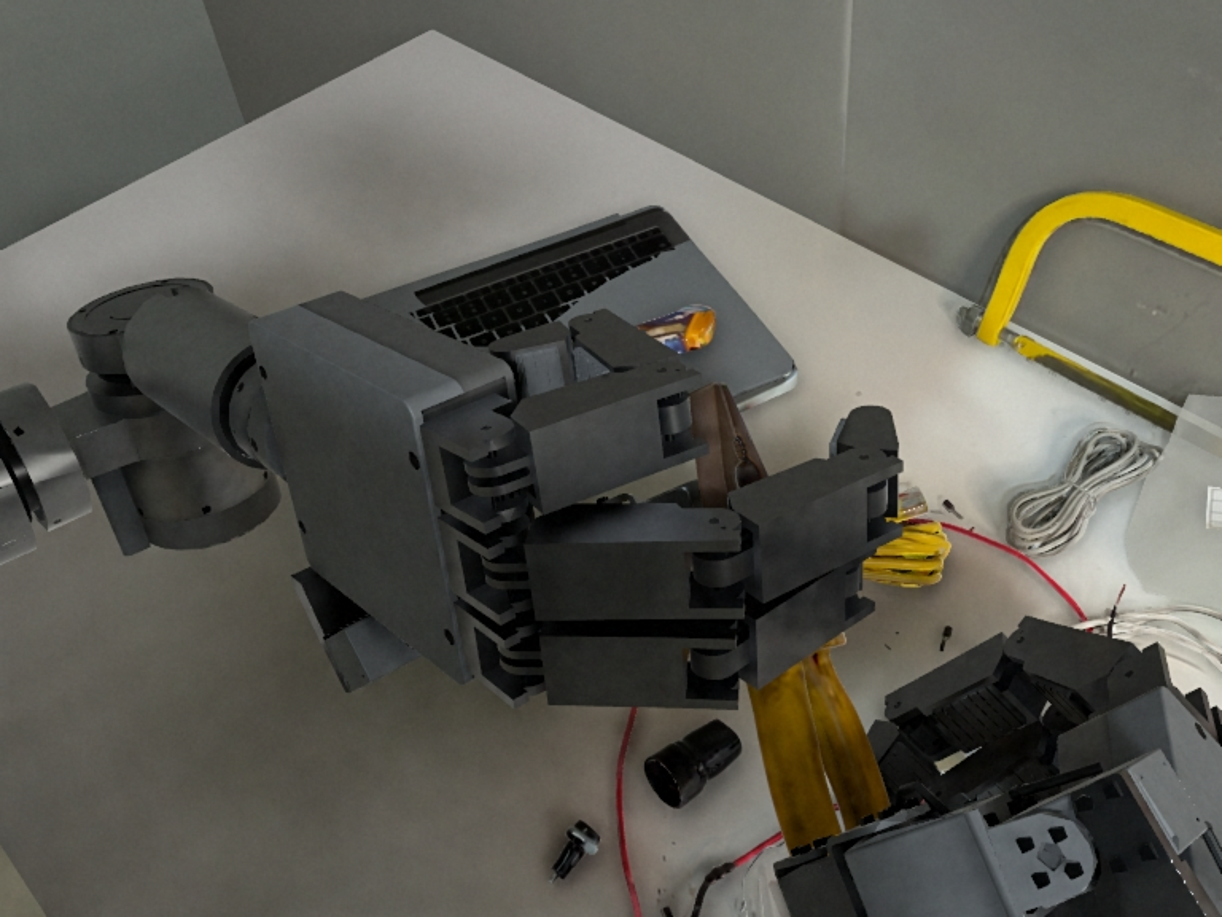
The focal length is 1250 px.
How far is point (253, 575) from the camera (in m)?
0.74
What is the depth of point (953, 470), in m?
0.75
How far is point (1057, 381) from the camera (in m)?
0.79
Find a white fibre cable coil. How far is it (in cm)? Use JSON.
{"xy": [1154, 615], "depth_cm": 66.5}
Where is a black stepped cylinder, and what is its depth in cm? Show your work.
Pixel: (678, 766)
Edge pixels: (654, 790), (736, 735)
Span in pixels = √((736 - 654)² + (790 - 735)²) = 99 px
True span ≈ 4.9 cm
Distance from the camera = focal length × true span / span in pixels = 1250 × 4.9 / 99 = 61.9 cm
